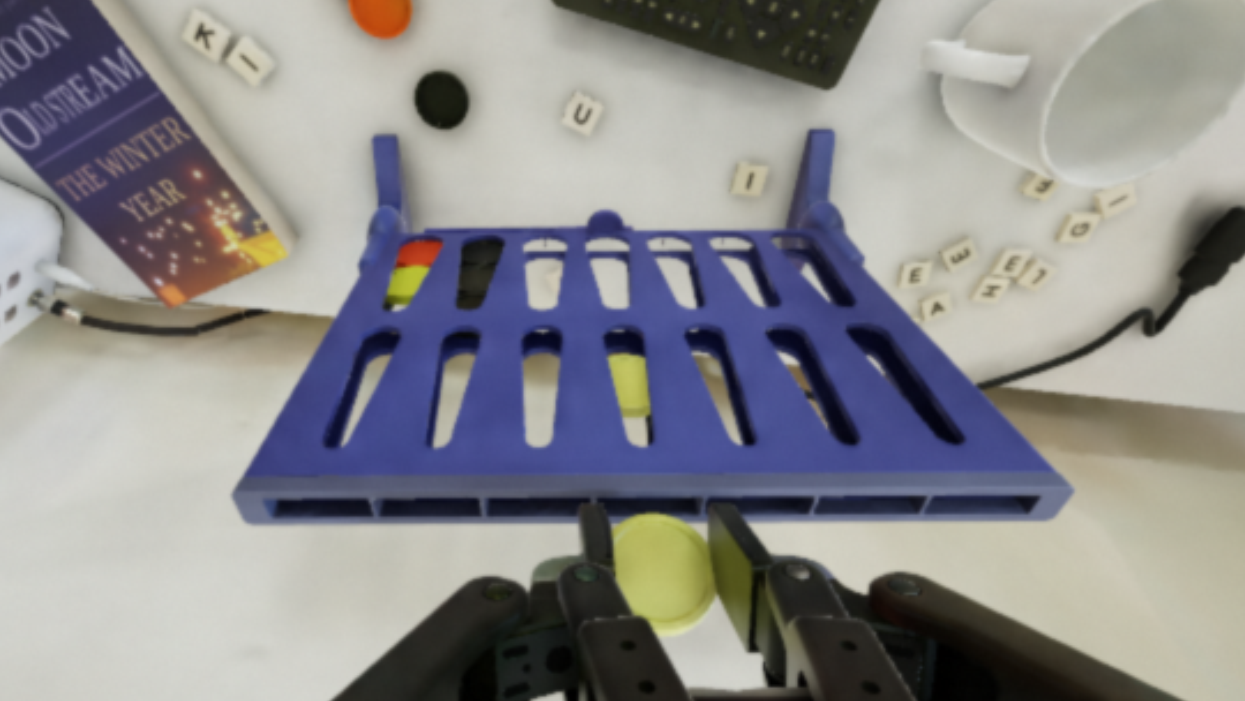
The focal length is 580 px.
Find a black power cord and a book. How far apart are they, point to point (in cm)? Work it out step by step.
Black power cord: pixel (1211, 247), depth ≈ 37.8 cm
Book: pixel (127, 137), depth ≈ 32.6 cm
Gap across the image ≈ 67.3 cm
Depth gap = 37.8 - 32.6 = 5.2 cm
Total distance = sqrt(gap across the image^2 + depth gap^2) = sqrt(67.3^2 + 5.2^2) = 67.5 cm
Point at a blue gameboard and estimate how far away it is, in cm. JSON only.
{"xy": [964, 455], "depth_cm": 18.7}
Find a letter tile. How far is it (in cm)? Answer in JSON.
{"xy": [206, 28], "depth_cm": 31.4}
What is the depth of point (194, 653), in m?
0.276
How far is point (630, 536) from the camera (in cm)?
16.8
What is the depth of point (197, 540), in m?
0.323
